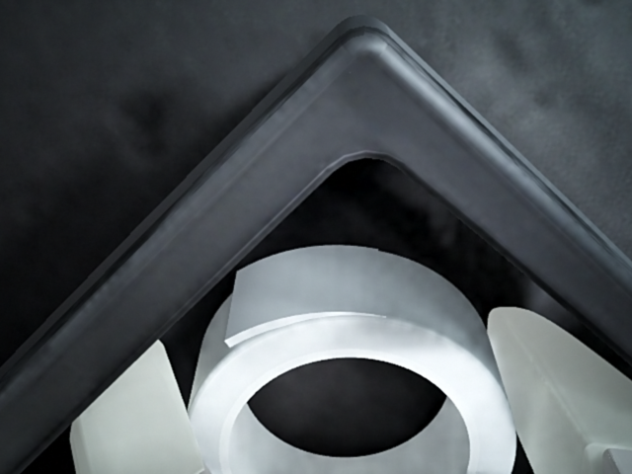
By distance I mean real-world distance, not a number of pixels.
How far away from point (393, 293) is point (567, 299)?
0.036 meters

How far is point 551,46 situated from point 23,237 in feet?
0.274

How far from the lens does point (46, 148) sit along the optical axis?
0.415ft

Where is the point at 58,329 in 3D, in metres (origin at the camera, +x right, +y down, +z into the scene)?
(-0.026, 0.009, 0.085)

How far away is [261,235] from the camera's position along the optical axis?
0.265 ft

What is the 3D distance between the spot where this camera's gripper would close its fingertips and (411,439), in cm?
2.1

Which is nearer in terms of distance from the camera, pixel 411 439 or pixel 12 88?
pixel 12 88

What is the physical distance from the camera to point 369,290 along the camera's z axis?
0.117 meters

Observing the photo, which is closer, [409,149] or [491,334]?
[409,149]

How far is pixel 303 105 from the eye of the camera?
0.247 ft

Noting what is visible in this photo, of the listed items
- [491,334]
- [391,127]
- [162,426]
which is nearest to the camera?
[391,127]

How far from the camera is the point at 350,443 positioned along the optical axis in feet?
0.486

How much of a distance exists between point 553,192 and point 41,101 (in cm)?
7.6

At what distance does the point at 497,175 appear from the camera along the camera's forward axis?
0.258ft

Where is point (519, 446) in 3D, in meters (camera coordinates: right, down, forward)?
(0.035, 0.036, 0.149)

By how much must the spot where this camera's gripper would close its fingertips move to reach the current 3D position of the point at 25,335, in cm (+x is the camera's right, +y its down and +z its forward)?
(-6.0, 0.1, 0.3)

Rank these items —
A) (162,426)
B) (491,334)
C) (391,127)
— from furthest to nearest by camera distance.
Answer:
(491,334) > (162,426) > (391,127)

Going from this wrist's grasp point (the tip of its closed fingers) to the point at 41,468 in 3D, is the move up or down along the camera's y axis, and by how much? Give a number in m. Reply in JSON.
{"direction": "down", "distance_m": 0.020}

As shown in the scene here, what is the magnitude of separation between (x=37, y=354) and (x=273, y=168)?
0.032m

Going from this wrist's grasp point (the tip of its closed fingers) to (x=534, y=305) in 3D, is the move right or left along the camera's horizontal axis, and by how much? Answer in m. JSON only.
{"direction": "right", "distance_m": 0.023}

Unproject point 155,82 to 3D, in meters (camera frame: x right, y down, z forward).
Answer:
(-0.023, -0.022, 0.122)

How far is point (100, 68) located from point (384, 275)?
1.95 inches

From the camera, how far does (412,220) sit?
0.129 meters

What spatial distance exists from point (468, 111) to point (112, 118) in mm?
64

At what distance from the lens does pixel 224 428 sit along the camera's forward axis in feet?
0.394

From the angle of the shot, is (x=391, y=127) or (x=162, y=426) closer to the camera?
(x=391, y=127)

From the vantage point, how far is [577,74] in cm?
12.3
